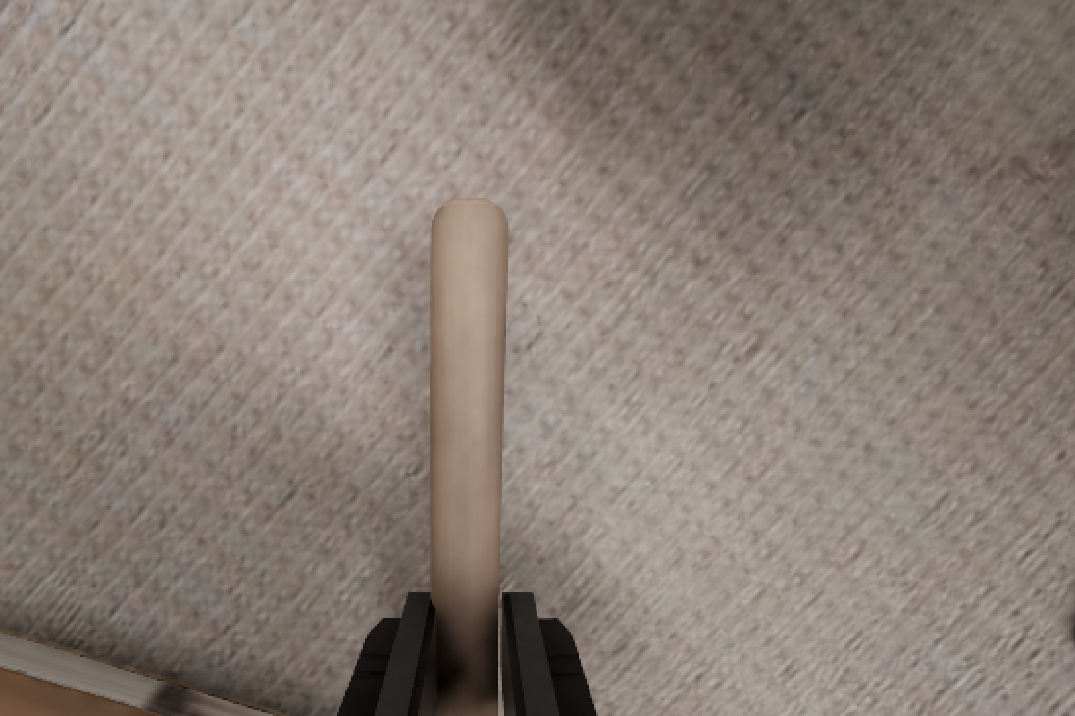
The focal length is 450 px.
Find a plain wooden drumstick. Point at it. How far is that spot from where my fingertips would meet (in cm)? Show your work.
Where the fingertips would meet: at (469, 652), depth ≈ 9.5 cm
Plain wooden drumstick: at (465, 416), depth ≈ 8.4 cm
Forward = object depth - fingertip depth = 8.4 - 9.5 = -1.1 cm
Right of the fingertips ≈ -0.1 cm
Down from the fingertips ≈ -5.1 cm
Straight-line distance = √(forward² + right² + down²) = √((-1.1)² + (-0.1)² + (-5.1)²) = 5.2 cm
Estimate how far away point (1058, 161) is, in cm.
14.0
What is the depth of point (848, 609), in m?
0.16
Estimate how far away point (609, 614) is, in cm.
15.6
